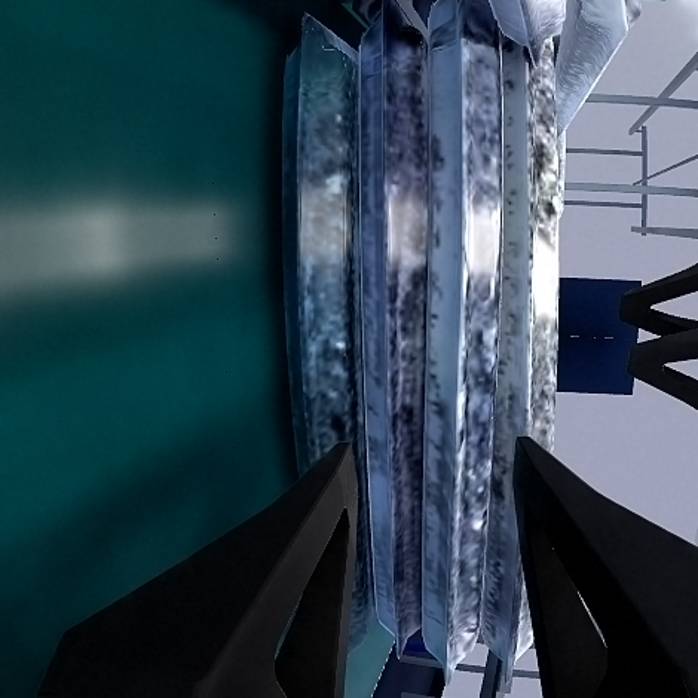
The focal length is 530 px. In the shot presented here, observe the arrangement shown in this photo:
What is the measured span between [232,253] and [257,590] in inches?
3.22

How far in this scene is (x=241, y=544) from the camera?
67 mm

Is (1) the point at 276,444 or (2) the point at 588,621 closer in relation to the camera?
(2) the point at 588,621

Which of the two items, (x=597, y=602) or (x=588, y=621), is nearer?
(x=597, y=602)

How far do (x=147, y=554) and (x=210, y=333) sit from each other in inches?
1.90

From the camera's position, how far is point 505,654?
0.475ft

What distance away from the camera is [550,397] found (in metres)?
0.14

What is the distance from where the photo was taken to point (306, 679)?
0.276ft

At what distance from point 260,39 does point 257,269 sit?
5.9 centimetres

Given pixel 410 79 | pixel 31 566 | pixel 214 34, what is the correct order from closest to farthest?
pixel 31 566 < pixel 214 34 < pixel 410 79

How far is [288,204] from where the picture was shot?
0.433 ft

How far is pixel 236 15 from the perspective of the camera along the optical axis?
10.6cm

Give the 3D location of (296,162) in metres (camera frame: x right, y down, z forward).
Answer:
(-0.014, -0.045, 0.123)

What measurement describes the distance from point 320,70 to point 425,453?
0.10m

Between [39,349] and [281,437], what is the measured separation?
0.278ft

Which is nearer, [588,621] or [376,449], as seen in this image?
[588,621]

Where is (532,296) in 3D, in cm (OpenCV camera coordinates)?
(4.7, -1.4, 13.0)

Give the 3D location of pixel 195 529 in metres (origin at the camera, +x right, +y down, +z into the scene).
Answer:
(-0.035, 0.039, 0.109)

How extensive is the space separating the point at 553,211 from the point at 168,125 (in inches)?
3.92

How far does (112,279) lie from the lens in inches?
3.33

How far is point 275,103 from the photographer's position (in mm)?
129

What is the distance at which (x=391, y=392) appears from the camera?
0.14 metres

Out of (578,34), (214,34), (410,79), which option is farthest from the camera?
(578,34)
